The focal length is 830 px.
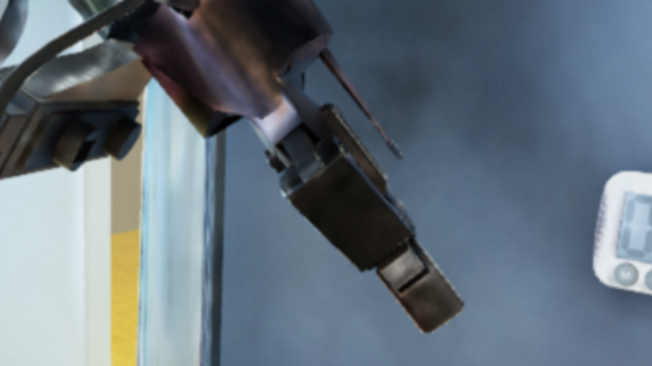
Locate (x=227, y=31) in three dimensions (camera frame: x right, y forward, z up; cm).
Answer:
(-3.8, 32.6, 5.9)

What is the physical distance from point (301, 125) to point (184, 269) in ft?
1.169

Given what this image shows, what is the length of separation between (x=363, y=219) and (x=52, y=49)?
0.134 meters

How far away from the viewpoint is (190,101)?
34.1cm

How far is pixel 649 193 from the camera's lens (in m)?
0.407

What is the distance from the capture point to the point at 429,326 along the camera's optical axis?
36.1 centimetres

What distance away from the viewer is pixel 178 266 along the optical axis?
653 mm

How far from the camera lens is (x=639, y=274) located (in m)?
0.411

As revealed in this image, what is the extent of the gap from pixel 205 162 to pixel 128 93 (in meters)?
0.220

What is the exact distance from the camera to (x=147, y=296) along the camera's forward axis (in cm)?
67.4

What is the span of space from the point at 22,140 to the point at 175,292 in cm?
37.1

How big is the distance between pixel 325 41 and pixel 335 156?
69 mm

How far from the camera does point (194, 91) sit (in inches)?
13.20

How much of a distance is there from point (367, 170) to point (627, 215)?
0.149 meters

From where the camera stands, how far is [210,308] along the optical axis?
624mm

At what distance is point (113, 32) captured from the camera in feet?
1.141

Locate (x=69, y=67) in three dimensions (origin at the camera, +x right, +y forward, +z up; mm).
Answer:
(-99, 322, 44)

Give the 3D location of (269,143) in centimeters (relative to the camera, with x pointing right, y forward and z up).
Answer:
(-2.2, 32.9, 1.5)
